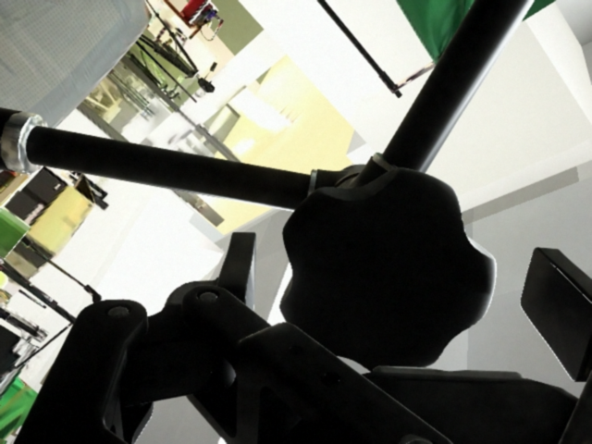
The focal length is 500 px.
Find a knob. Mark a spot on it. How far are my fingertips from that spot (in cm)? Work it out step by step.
Where the fingertips would meet: at (384, 250), depth ≈ 17.1 cm
Knob: at (391, 237), depth ≈ 15.6 cm
Forward = object depth − fingertip depth = 15.6 − 17.1 = -1.5 cm
Right of the fingertips ≈ -0.1 cm
Down from the fingertips ≈ -0.5 cm
Straight-line distance = √(forward² + right² + down²) = √((-1.5)² + (-0.1)² + (-0.5)²) = 1.6 cm
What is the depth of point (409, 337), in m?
0.17
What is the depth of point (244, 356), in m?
0.09
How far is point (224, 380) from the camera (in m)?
0.12
